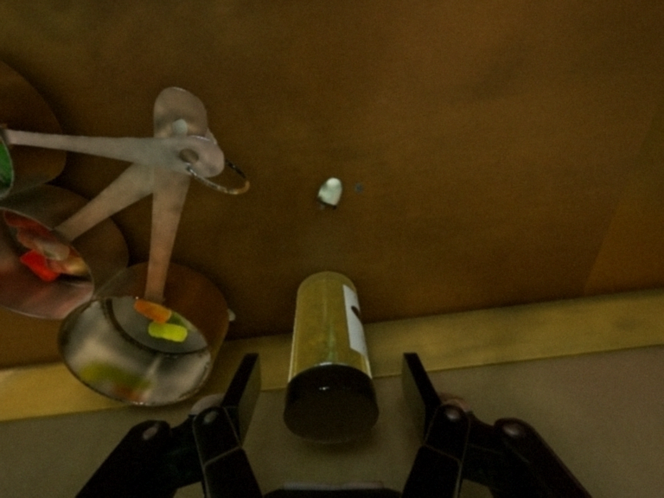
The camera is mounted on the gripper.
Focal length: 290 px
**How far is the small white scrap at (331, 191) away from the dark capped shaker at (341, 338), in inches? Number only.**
3.2

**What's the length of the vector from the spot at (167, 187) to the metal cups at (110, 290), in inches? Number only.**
2.9

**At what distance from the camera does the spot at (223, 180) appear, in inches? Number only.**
6.4

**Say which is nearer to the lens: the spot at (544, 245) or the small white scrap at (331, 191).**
small white scrap at (331, 191)

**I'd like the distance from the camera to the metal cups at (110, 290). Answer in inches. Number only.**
6.0

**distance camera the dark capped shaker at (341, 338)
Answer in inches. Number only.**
5.7

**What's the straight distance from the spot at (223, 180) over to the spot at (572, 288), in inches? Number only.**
10.0

